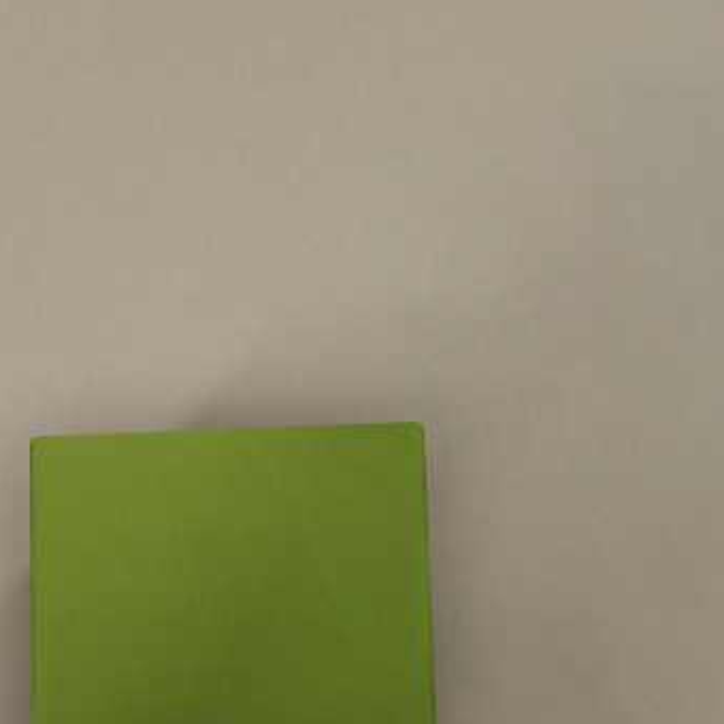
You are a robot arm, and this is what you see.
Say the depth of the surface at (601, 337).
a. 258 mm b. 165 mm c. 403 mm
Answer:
b
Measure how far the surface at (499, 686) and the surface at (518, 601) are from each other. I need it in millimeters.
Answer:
7 mm
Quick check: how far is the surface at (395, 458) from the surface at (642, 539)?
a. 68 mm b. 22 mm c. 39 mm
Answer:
c
